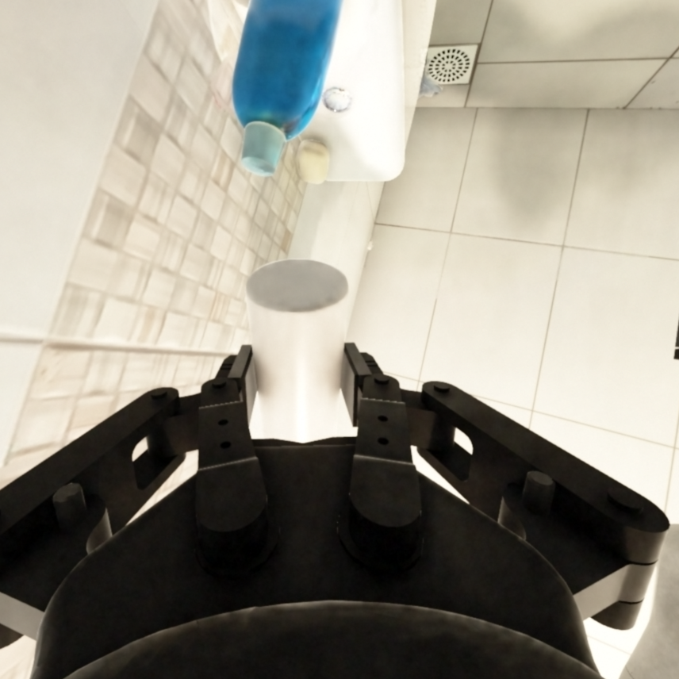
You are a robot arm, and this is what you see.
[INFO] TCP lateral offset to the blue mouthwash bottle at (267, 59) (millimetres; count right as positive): -20
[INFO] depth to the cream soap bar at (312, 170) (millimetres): 484
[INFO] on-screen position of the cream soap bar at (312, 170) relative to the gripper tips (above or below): above
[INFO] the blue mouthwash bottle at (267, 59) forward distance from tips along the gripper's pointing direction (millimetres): 139
